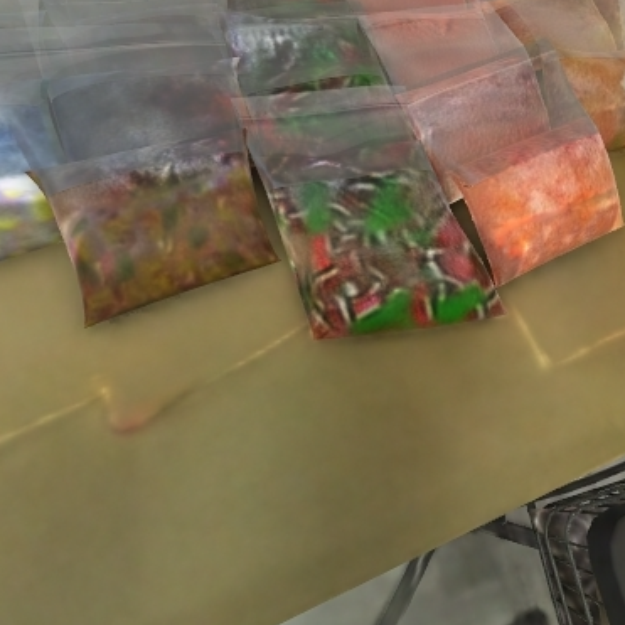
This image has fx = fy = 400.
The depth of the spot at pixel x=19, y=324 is 295 mm.
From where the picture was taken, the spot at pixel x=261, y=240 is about 284 mm away.
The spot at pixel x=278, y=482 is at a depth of 253 mm.
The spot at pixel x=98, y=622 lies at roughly 246 mm from the camera.
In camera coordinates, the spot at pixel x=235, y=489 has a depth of 255 mm.
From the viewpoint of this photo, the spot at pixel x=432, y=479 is 244 mm away.
